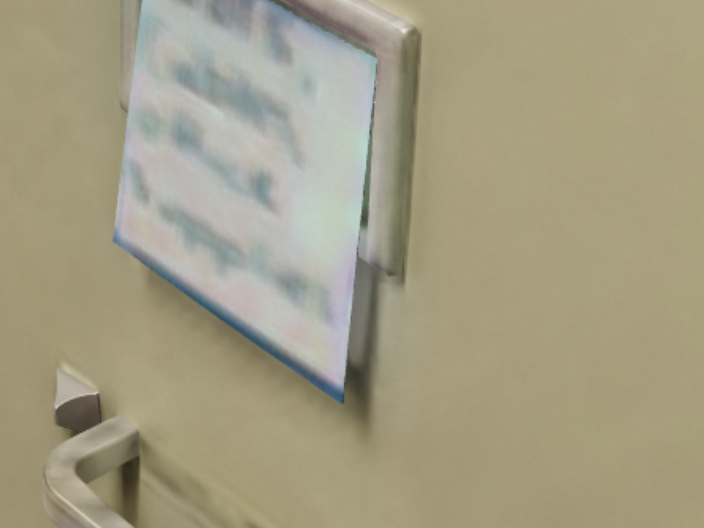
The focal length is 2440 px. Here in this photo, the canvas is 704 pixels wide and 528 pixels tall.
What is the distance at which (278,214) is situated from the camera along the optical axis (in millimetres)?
501

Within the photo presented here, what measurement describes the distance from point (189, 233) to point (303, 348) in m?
0.040

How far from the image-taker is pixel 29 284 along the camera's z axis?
0.602 m

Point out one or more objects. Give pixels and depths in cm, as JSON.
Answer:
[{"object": "paper note", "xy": [257, 183], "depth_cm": 50.3}]

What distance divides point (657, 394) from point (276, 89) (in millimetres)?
103

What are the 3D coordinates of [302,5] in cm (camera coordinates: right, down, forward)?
(-1.0, -5.1, 47.7)

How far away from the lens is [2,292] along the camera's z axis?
0.613 m

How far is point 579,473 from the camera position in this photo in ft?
1.532

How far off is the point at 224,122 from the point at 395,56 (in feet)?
0.192

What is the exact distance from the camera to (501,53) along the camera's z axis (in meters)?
0.444

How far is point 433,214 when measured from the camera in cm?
47.4

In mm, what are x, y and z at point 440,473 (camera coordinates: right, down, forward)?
(18, 43, 500)

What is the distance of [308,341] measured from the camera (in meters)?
0.505

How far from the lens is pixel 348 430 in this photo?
0.519 m

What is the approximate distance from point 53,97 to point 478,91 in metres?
0.146
